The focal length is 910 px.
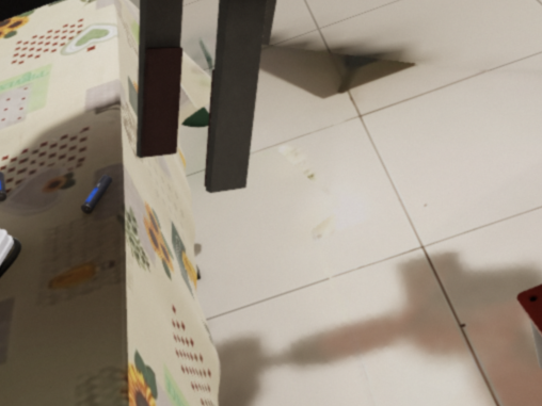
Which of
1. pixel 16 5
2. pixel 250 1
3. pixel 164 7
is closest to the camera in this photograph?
pixel 250 1

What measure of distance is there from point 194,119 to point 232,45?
1309 mm

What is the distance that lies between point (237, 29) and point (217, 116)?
3.9 centimetres

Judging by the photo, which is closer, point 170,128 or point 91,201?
point 170,128

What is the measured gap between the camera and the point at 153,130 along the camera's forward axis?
1.472ft

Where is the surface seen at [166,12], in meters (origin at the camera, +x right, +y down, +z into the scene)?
(-0.050, -0.092, 0.437)

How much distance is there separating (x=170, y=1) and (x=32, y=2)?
1225 mm

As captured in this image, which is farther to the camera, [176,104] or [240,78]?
[176,104]

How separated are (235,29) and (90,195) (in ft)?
1.400

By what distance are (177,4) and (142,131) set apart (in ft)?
0.210

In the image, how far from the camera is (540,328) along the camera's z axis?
1204mm

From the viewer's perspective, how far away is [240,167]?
414 mm

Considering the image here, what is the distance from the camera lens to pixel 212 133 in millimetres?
400

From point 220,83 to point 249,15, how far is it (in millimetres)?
31

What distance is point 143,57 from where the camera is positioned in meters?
0.437

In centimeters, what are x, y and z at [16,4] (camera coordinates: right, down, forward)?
(-44.3, -34.5, 157.7)

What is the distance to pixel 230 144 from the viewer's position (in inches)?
15.98

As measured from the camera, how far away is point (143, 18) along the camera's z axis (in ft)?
1.419

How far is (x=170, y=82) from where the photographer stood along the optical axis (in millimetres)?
447

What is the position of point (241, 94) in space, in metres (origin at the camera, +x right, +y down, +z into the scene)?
(-0.013, -0.048, 0.400)

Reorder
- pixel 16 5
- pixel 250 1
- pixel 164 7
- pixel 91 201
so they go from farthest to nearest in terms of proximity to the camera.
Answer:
pixel 16 5, pixel 91 201, pixel 164 7, pixel 250 1

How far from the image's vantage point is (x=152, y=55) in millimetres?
435

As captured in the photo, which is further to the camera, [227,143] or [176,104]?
[176,104]
